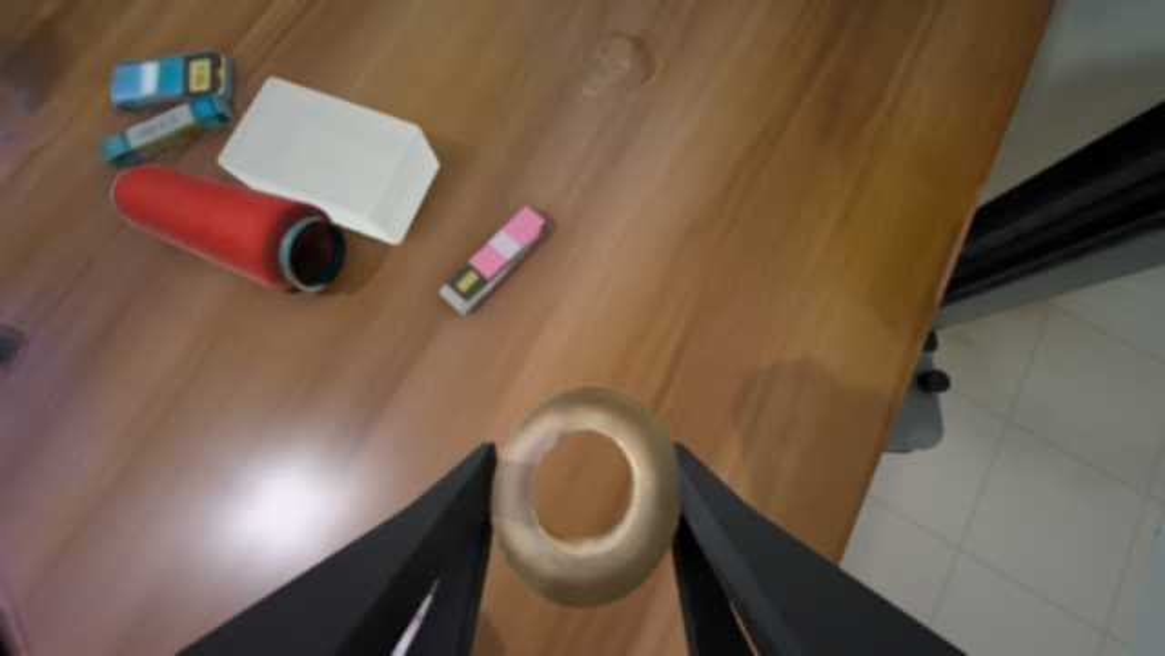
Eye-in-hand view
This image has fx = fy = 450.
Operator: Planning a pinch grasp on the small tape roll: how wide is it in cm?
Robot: 4.1 cm
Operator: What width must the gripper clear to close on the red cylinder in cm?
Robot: 4.5 cm
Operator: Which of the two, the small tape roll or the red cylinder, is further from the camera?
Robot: The red cylinder
